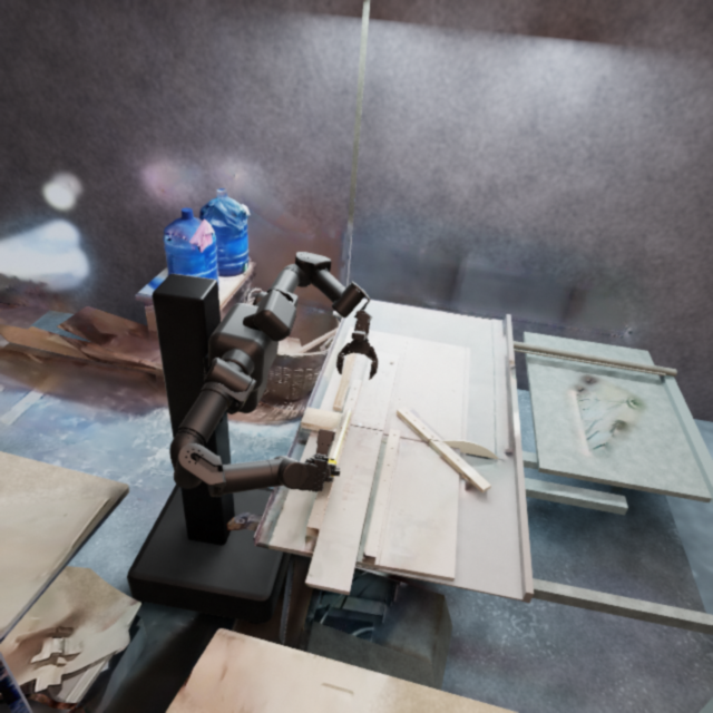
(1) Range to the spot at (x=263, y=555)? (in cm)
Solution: The camera depth at the spot at (x=263, y=555) is 237 cm.
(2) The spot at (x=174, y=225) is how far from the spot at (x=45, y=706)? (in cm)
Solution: The estimated distance from the spot at (x=174, y=225) to the spot at (x=45, y=706) is 211 cm.
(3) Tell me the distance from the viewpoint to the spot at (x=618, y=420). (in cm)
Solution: The spot at (x=618, y=420) lies at roughly 249 cm from the camera.
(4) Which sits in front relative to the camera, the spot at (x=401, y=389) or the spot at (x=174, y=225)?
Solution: From the camera's viewpoint, the closer of the spot at (x=401, y=389) and the spot at (x=174, y=225) is the spot at (x=401, y=389).
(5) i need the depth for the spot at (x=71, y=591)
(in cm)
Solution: The depth of the spot at (x=71, y=591) is 219 cm.
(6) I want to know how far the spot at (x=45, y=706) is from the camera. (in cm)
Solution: The spot at (x=45, y=706) has a depth from the camera of 196 cm.
